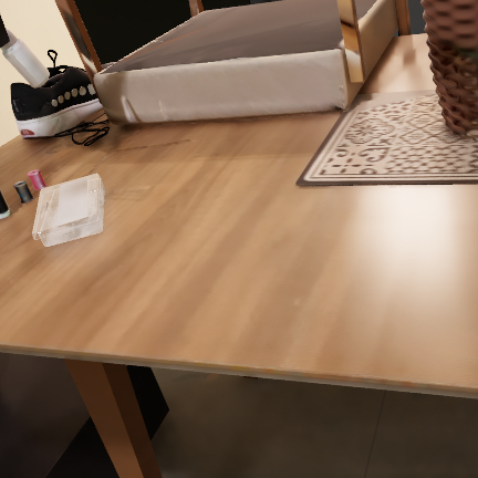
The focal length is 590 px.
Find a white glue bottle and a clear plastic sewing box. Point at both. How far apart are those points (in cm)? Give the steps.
White glue bottle: pixel (40, 74), depth ≈ 74.4 cm
Clear plastic sewing box: pixel (82, 218), depth ≈ 66.0 cm
Offset in the image plane ≈ 20.4 cm
Depth offset = 74.4 - 66.0 = 8.4 cm
Distance = sqrt(offset in the image plane^2 + depth offset^2) = sqrt(20.4^2 + 8.4^2) = 22.1 cm
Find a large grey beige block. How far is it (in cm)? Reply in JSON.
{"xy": [234, 68], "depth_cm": 86.0}
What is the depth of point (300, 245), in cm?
57.8
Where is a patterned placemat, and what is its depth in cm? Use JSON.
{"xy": [384, 138], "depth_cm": 75.0}
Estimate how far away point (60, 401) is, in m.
1.21
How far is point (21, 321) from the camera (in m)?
0.55
